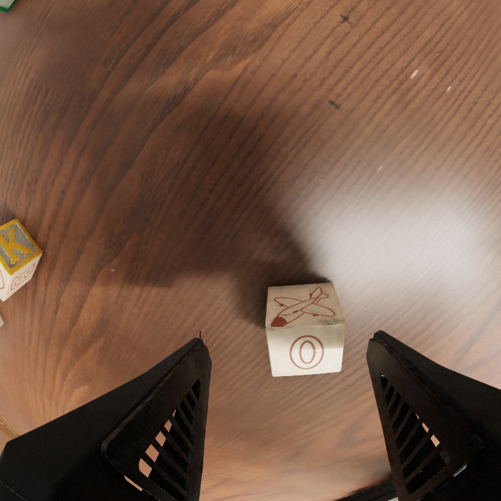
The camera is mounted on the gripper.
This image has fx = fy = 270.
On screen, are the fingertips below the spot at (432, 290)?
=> Yes.
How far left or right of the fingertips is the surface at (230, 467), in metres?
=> 0.055 m to the left.
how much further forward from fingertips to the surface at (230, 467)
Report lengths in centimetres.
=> 3.7 cm.
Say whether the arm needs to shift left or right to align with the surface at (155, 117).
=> Left.
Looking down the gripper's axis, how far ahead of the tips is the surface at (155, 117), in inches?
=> 1.3 in.
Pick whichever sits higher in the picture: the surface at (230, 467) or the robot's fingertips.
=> The robot's fingertips.
